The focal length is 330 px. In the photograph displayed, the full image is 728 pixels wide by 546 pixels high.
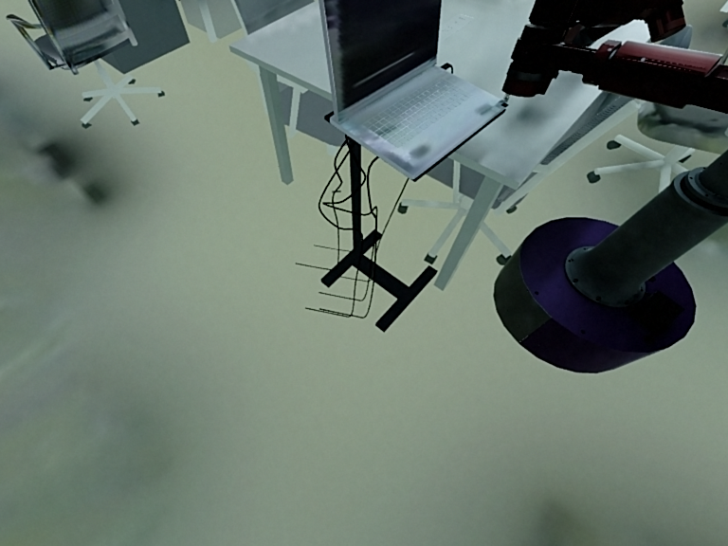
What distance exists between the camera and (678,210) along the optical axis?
0.983m

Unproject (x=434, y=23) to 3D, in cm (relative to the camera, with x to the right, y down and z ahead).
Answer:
(16.3, -61.9, 85.6)

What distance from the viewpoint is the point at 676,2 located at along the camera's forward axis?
0.786m

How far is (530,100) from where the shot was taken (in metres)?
1.136

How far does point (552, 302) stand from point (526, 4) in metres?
1.251

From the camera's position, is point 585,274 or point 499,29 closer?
point 585,274

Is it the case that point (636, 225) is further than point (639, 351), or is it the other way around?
point (639, 351)

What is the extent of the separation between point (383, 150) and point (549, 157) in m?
0.602

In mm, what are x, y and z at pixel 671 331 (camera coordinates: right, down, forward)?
(975, 186, 1235)

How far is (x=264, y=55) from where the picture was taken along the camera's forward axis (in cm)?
124.7

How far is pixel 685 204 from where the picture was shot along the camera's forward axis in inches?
37.80

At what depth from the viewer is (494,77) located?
120.3cm

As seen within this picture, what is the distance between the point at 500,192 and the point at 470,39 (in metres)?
0.606

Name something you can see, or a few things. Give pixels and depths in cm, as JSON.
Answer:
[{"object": "laptop", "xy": [441, 113], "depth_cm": 83.8}]

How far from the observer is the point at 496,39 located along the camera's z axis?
1341mm

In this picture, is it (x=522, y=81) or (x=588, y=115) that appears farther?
(x=588, y=115)

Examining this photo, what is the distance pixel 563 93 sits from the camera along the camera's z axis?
1.163 metres

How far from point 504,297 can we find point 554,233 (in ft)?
1.007
